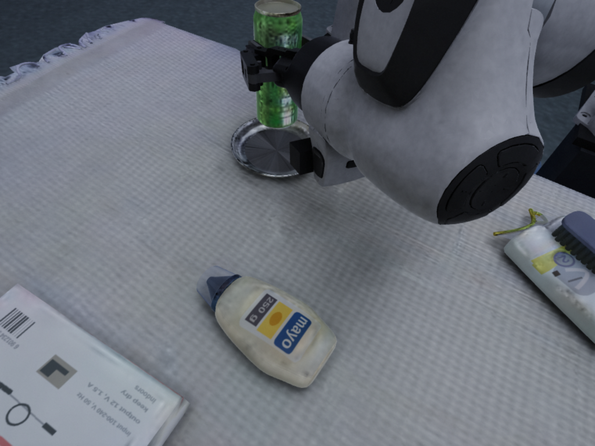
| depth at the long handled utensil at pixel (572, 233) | 421 millimetres |
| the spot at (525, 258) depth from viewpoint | 447 millimetres |
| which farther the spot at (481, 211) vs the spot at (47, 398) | the spot at (47, 398) |
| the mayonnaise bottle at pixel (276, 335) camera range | 353 millimetres |
